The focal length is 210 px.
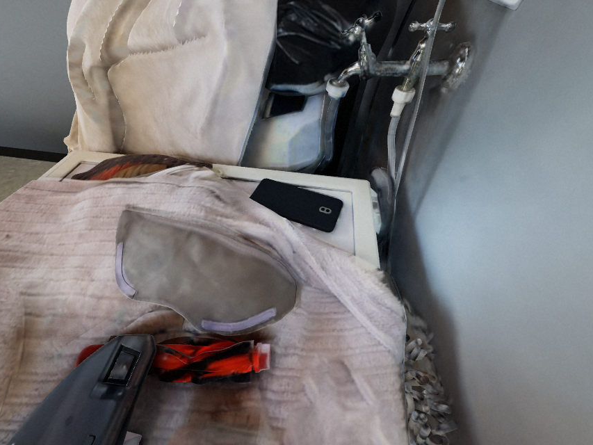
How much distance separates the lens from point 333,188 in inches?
15.34

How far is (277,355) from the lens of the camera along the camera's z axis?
0.229 meters

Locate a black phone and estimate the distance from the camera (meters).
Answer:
(294, 204), 0.356 meters

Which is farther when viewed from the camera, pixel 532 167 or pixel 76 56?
pixel 76 56

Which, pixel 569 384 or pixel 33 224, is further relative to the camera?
pixel 33 224

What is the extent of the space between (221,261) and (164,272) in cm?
6.3

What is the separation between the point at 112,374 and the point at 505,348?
34.3 cm

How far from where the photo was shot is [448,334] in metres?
0.278

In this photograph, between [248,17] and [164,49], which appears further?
[164,49]

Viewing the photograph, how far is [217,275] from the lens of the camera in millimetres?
239

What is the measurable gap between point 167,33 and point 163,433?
0.499m

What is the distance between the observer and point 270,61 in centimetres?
33.7

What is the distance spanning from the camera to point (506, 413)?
196 millimetres

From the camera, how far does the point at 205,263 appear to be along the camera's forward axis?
0.239 meters

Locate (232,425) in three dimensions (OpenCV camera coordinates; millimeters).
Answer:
(-61, 187, 193)

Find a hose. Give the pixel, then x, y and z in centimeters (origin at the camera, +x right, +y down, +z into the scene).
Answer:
(391,156), at (17.2, -12.2, 41.5)

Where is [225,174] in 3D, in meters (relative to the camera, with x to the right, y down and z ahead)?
(-0.138, -0.090, 0.397)

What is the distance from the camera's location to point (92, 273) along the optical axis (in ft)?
0.832

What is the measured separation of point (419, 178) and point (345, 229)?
180 mm
